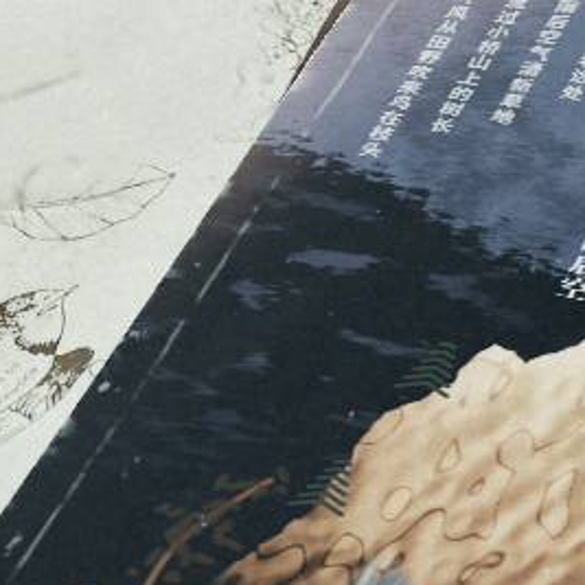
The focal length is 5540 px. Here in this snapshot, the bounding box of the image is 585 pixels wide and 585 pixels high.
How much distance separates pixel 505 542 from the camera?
635 mm

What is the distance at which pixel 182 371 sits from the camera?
2.178 feet

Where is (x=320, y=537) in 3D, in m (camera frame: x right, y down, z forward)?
(0.003, 0.028, 0.637)

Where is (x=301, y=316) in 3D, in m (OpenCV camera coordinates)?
(0.001, 0.003, 0.670)

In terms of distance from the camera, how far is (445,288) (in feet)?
2.21

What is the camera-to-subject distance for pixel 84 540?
0.64 metres

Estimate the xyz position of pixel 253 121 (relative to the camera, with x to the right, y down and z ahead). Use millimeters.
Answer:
(-10, -44, 1430)

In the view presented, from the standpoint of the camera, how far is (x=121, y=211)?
4.607 ft

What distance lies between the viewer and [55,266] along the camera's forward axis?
138.9 cm

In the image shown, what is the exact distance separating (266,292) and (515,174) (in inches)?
1.45

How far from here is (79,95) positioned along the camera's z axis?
1444 millimetres

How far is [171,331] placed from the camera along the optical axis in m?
0.67

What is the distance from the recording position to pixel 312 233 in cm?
68.3
